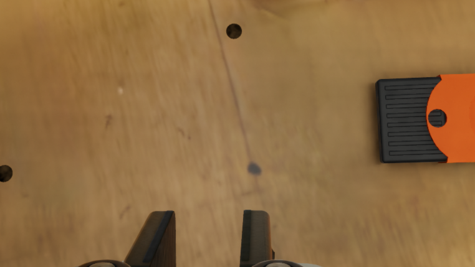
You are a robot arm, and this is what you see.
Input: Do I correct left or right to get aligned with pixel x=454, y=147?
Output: right
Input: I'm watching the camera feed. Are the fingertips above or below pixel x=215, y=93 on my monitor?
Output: below
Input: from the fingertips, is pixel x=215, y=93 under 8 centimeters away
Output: no
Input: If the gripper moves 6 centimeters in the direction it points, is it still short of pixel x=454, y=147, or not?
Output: yes
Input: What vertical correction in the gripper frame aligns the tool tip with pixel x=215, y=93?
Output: up by 1.3 centimeters
